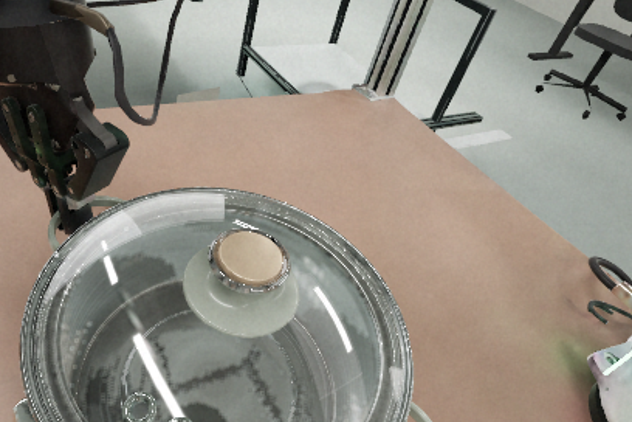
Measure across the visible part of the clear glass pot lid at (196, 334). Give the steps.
Actual size ~ 21.6 cm
Opposite edges: (34, 334), (401, 334)
Apparent size = 401 - 34 = 367 px
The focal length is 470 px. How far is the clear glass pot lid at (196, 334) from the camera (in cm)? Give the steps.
Depth = focal length * actual size / apparent size = 470 * 21.6 / 367 = 27.7 cm
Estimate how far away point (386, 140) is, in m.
0.817
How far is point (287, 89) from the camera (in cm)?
218.3
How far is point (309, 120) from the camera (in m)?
0.811
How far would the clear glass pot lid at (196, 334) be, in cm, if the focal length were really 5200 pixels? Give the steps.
Depth = focal length * actual size / apparent size = 5200 * 21.6 / 367 = 306.0 cm
